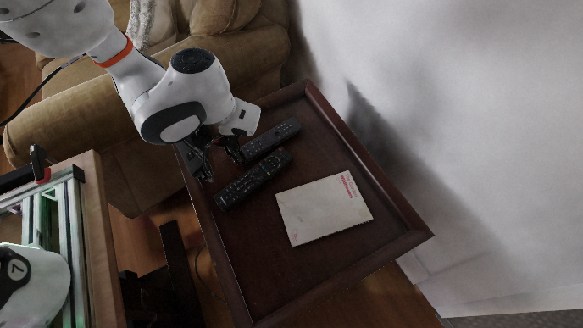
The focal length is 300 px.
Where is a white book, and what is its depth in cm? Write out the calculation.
Location: (319, 218)
Endpoints: (283, 221), (360, 195)
Apparent size = √((360 - 283)² + (221 - 195)²) = 81 px
Physical size ≈ 18.5 cm
Depth = focal length × physical size / apparent size = 300 × 18.5 / 81 = 68.5 cm
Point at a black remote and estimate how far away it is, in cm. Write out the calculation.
Location: (269, 166)
Endpoints: (218, 205), (288, 153)
Apparent size = √((288 - 218)² + (205 - 153)²) = 87 px
Physical size ≈ 20.9 cm
Depth = focal length × physical size / apparent size = 300 × 20.9 / 87 = 72.1 cm
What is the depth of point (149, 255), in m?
1.310
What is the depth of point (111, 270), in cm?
61.6
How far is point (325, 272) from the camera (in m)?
0.616
